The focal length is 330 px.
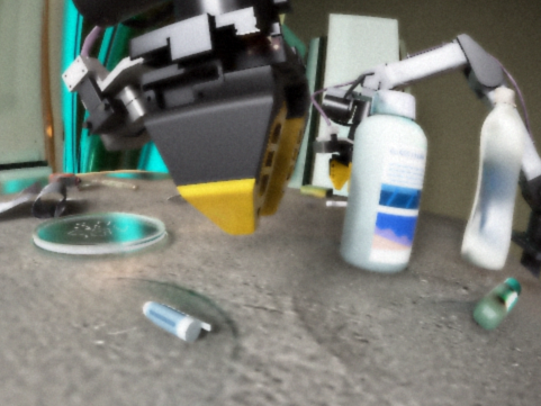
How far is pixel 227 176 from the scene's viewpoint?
13.3 centimetres

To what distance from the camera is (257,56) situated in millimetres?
140

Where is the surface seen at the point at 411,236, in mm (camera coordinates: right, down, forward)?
(136, 29, 299)

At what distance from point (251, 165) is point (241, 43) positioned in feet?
0.22

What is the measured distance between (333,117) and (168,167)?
2.086 ft

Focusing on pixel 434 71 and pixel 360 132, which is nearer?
pixel 360 132

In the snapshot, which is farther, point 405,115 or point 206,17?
point 405,115

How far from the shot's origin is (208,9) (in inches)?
5.51

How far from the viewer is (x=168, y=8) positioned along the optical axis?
192 mm

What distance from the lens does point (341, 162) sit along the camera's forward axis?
72.2 centimetres

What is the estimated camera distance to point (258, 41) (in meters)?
0.13

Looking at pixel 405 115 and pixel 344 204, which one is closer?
pixel 405 115

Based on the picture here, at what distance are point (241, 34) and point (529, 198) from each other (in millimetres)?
721

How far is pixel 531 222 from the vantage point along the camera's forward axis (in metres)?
0.56

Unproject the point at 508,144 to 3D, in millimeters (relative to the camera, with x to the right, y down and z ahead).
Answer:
(289, -80, 328)

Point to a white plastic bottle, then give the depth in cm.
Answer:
[493, 211], 34.6 cm

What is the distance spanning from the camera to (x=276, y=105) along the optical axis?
0.413 feet

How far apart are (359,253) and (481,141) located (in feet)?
0.78
